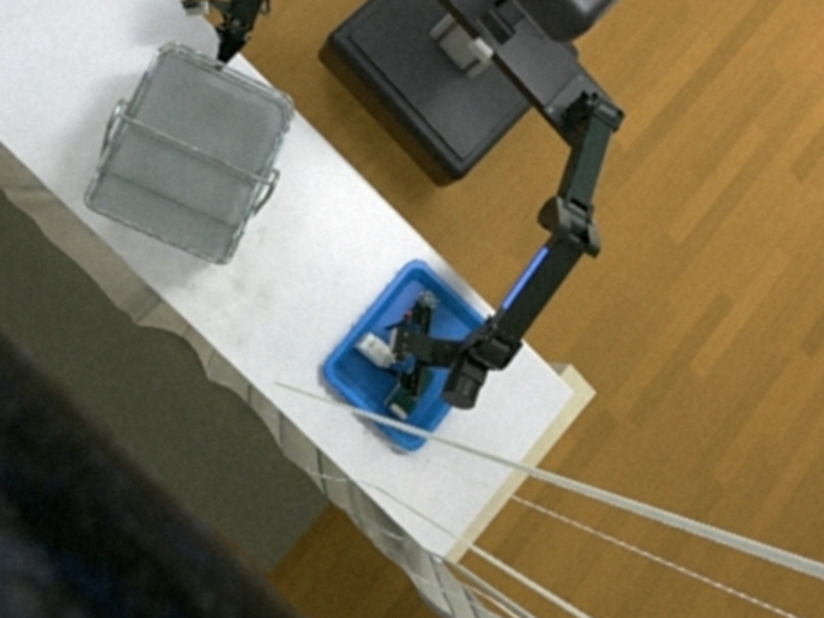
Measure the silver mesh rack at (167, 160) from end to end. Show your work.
Real span ≈ 32.9 cm
Edge pixels: (154, 238), (230, 67)
Span in pixels = √((230 - 154)² + (238 - 67)²) = 187 px
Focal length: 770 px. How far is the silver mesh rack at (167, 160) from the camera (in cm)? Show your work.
Distance = focal length · real span / span in pixels = 770 · 32.9 / 187 = 135.5 cm
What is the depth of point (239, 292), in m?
1.460
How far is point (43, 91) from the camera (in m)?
1.410
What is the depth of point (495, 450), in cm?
156.1
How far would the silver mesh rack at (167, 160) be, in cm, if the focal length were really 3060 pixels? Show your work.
Distance = focal length · real span / span in pixels = 3060 · 32.9 / 187 = 538.4 cm
